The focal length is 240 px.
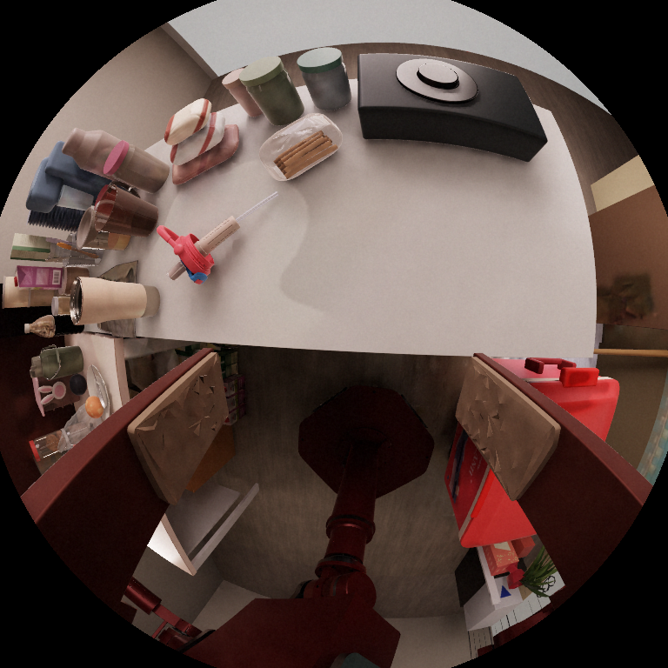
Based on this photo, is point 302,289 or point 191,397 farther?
point 302,289

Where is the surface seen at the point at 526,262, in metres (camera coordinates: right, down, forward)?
(0.318, -0.118, 0.302)

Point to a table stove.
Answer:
(487, 106)

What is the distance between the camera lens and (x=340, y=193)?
1.157 ft

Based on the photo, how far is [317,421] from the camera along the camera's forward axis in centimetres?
103.5

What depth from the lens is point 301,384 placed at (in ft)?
4.191

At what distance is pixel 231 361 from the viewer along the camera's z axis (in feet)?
4.231

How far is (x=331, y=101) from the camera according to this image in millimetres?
309

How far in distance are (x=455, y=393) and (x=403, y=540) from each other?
1183 millimetres

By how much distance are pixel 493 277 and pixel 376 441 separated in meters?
0.868

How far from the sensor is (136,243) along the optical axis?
45.5 centimetres

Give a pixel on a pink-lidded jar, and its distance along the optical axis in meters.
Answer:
[127,157], 0.288 meters

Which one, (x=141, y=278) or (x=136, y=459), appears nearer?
(x=136, y=459)

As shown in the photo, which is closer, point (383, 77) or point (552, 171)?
point (383, 77)

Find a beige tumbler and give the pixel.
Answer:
(94, 302)

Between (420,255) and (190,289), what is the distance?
16.83 inches

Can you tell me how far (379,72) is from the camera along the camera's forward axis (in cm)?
23.4

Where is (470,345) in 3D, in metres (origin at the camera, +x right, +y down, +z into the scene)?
(0.210, 0.018, 0.335)

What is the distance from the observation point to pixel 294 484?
1.354 meters

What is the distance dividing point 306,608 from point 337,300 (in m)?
0.551

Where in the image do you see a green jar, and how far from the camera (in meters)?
(283, 105), 0.300 meters

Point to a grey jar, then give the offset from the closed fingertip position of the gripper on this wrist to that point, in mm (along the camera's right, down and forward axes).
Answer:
(317, 70), offset (-30, -446, 160)
